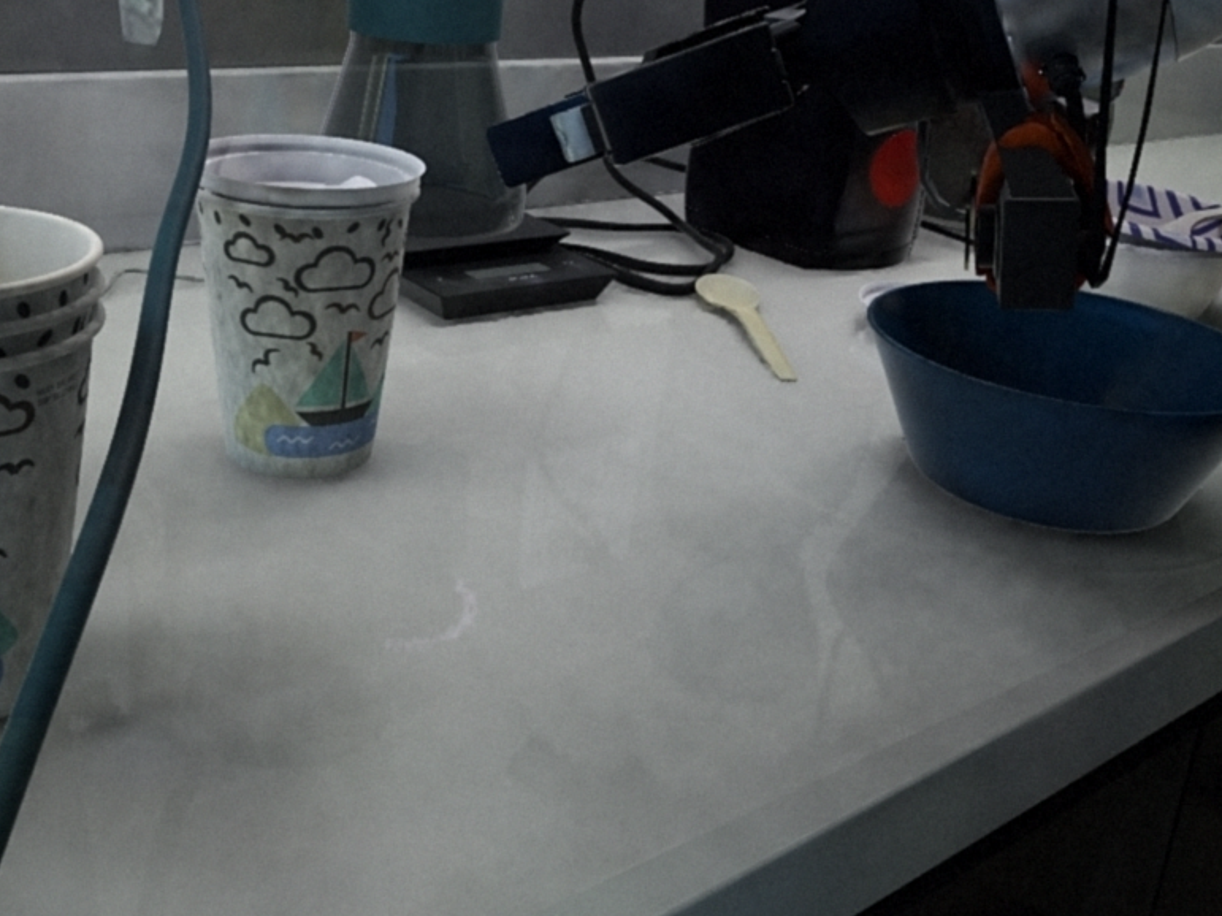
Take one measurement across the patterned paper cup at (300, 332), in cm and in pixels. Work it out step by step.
Actual size ~ 6.9 cm
Edge pixels: (210, 332), (391, 333)
Size in pixels = sqrt((391 - 210)**2 + (333 - 332)**2) = 181 px
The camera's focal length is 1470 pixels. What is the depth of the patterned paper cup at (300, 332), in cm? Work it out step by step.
Depth = focal length * actual size / size in pixels = 1470 * 6.9 / 181 = 56.0 cm
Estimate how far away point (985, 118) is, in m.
0.632
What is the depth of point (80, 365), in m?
0.403
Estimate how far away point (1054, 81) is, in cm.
45.4
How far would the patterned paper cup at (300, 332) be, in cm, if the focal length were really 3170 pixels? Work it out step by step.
Depth = focal length * actual size / size in pixels = 3170 * 6.9 / 181 = 120.8 cm
